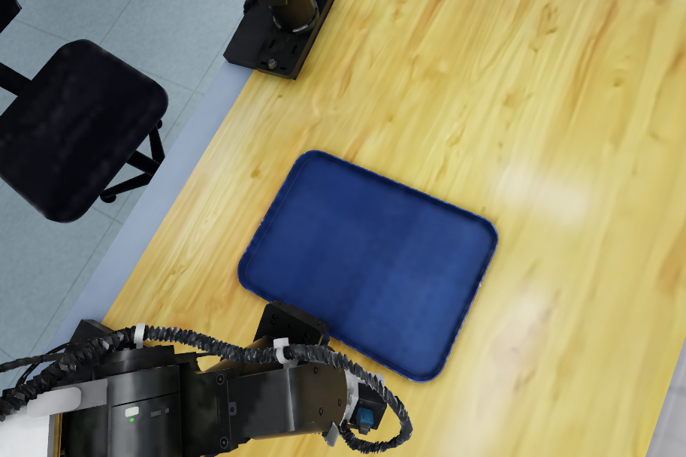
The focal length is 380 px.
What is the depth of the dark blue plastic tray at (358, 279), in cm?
51.0
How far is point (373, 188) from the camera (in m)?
0.519
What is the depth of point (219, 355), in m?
0.250
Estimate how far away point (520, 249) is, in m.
0.468
